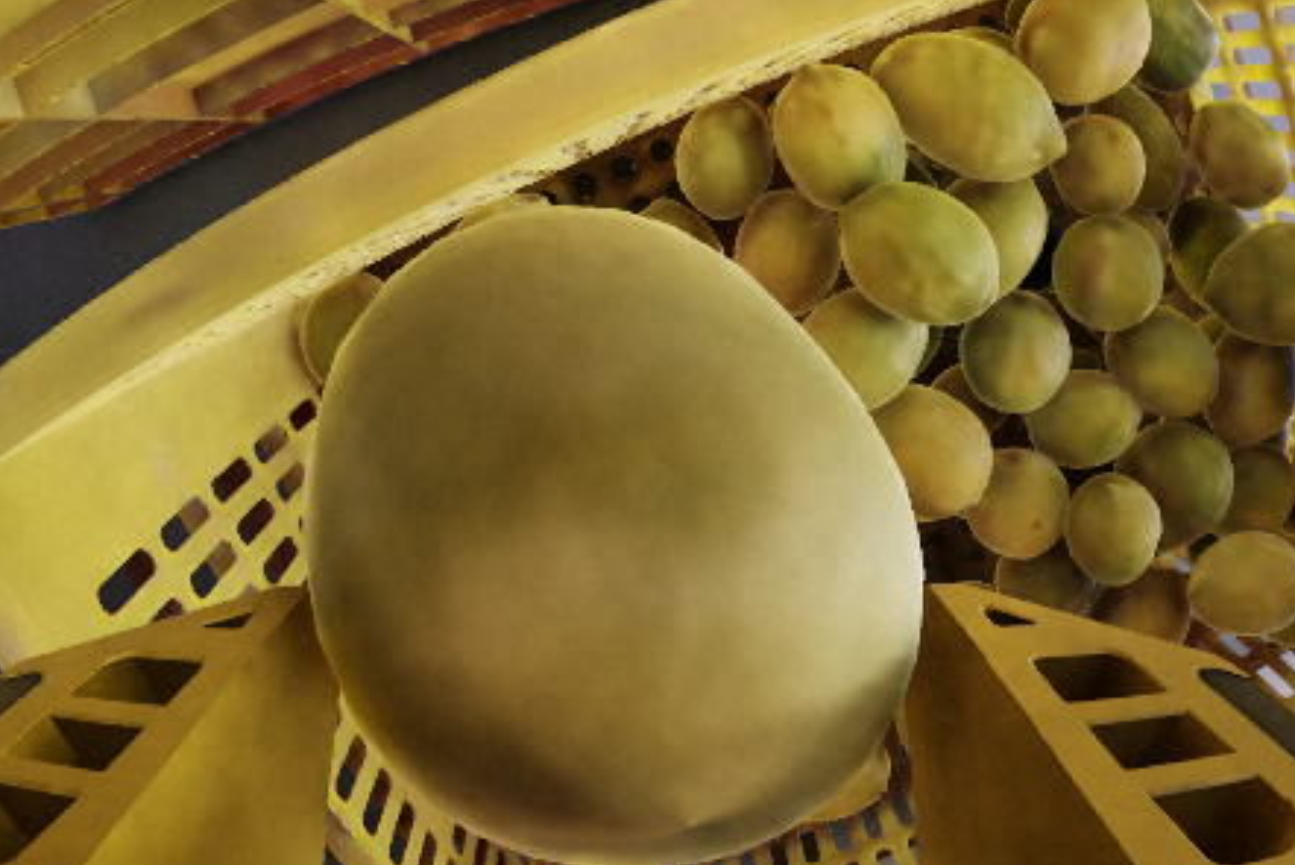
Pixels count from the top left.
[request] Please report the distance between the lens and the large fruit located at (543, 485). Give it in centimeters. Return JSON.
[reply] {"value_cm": 6.8}
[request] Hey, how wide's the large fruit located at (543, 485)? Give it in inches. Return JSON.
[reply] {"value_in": 2.2}
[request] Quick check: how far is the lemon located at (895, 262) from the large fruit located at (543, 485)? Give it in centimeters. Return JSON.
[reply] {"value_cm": 24.8}
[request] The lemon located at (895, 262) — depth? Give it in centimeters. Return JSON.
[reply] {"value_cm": 28.3}
